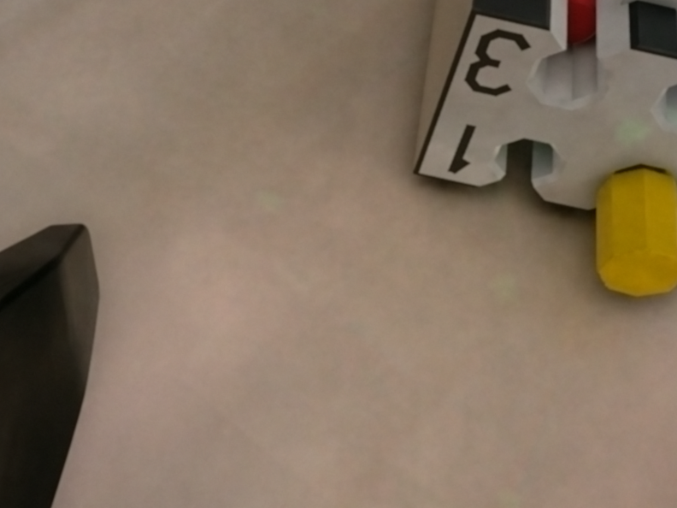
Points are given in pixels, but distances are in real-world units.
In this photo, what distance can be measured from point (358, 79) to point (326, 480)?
0.080 meters

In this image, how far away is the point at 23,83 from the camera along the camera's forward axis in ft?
0.570

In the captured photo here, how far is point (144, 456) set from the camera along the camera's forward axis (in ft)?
0.461

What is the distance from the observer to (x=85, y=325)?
107 millimetres

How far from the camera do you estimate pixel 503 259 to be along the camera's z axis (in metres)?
0.169

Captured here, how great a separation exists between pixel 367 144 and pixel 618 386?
6.1 centimetres

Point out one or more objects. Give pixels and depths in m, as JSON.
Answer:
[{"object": "yellow block", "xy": [641, 265], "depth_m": 0.154}]

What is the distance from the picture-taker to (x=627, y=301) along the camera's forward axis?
168mm

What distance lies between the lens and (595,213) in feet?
0.583

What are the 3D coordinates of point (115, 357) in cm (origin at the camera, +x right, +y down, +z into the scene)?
(-3.4, 1.6, 14.8)

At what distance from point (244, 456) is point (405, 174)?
61 millimetres

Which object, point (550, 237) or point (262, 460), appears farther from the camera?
point (550, 237)

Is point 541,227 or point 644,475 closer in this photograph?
point 644,475

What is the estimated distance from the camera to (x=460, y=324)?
16.1cm

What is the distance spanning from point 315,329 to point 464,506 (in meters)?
0.036

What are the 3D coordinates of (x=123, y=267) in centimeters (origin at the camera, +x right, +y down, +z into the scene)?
(-3.5, 0.2, 15.7)

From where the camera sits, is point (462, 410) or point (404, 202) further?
point (404, 202)

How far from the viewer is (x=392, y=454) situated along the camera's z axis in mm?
146
